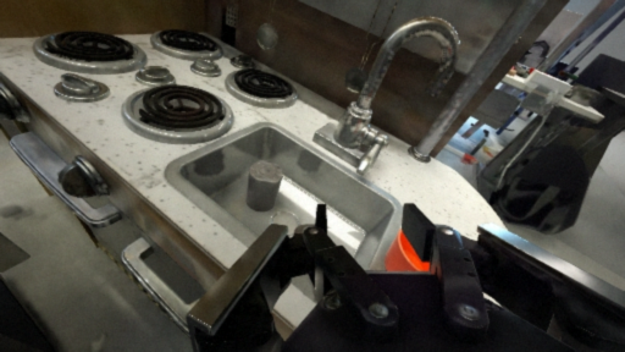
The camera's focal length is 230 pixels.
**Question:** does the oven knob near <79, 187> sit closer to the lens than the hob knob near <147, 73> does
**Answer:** Yes.

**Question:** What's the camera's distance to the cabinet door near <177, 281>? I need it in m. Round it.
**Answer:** 0.34

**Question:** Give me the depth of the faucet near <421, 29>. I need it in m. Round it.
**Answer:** 0.26

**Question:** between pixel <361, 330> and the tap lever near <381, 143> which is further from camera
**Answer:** tap lever near <381, 143>

